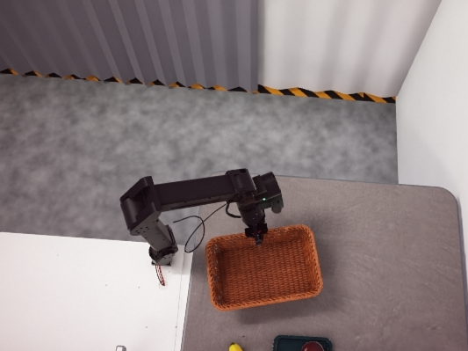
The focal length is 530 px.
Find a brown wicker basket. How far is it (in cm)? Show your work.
Pixel: (228, 288)
Endpoints: (208, 275), (317, 258)
Span in pixels = √((317 − 208)² + (275 − 258)²) = 110 px
Physical span ≈ 29.6 cm
Distance from the camera = focal length × physical span / span in pixels = 530 × 29.6 / 110 = 142.6 cm
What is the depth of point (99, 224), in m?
2.33
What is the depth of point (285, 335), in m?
1.43
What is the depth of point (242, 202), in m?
1.27
